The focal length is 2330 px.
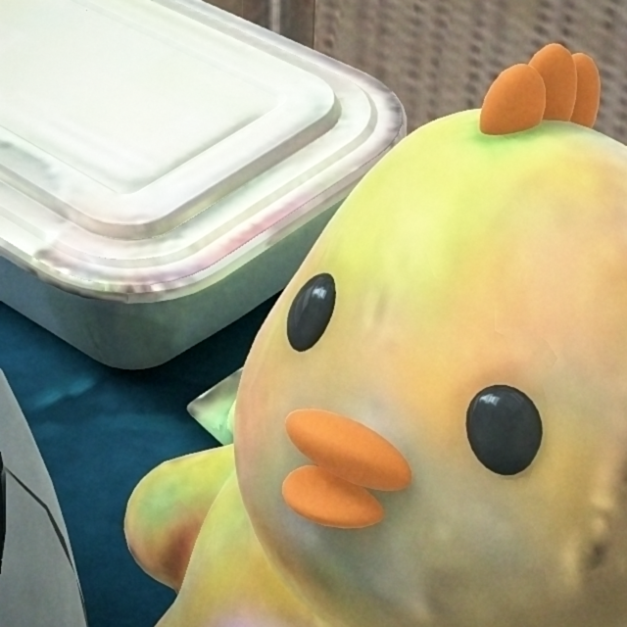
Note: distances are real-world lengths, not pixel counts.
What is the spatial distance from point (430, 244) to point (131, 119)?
27.3 cm

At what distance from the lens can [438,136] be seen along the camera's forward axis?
441 mm

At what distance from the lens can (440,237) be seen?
425 millimetres

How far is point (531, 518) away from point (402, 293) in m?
0.047

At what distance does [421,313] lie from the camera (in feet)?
1.394

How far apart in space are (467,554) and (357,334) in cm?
4.5

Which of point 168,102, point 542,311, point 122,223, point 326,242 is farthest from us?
point 168,102

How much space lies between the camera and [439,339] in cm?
42.4

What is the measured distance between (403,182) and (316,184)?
23.3 centimetres

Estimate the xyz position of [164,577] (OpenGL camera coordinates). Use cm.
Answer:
(-3.4, -5.9, -52.4)

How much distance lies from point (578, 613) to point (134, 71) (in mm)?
321

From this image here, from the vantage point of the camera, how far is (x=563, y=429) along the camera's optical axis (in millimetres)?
420

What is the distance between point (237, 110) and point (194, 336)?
0.068m

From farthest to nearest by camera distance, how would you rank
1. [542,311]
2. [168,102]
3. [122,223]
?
1. [168,102]
2. [122,223]
3. [542,311]

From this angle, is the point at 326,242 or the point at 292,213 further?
the point at 292,213

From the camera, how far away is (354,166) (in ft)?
2.213

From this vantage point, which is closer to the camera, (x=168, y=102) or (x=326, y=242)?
(x=326, y=242)

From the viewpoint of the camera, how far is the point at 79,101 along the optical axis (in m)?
0.692

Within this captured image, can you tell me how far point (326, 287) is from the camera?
438mm

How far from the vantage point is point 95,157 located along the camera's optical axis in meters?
0.669

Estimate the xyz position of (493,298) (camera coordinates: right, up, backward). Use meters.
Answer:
(0.032, 0.003, -0.420)

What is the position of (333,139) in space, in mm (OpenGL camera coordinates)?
(6, 51, -682)

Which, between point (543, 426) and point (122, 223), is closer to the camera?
point (543, 426)
